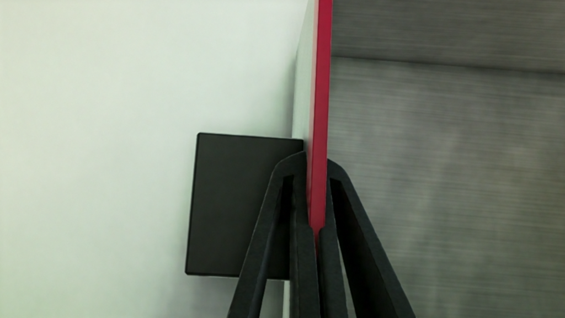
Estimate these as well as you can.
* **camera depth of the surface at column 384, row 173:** 17.2 cm
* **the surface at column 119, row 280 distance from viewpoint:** 16.6 cm
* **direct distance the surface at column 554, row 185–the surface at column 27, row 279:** 17.8 cm
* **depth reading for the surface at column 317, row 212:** 9.8 cm
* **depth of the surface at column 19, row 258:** 16.5 cm
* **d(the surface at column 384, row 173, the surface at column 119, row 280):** 9.4 cm
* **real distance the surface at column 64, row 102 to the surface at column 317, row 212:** 11.6 cm
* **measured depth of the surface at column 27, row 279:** 16.4 cm
